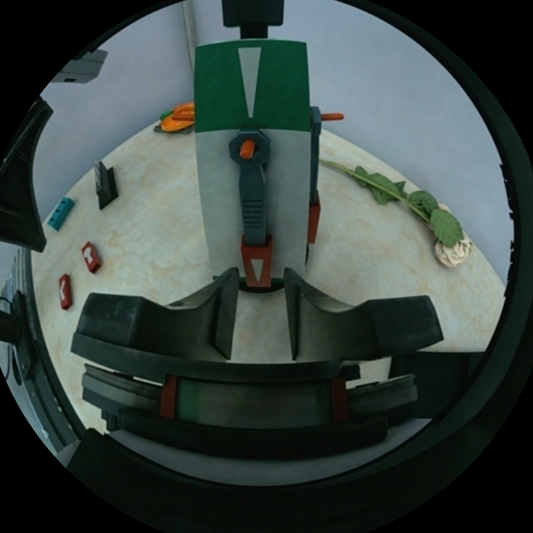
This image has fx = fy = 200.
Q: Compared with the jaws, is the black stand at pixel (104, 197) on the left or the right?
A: left
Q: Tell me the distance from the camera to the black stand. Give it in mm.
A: about 251 mm
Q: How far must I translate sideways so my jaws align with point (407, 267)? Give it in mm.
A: 204 mm right
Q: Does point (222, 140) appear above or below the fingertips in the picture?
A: above
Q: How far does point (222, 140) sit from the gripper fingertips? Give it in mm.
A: about 92 mm
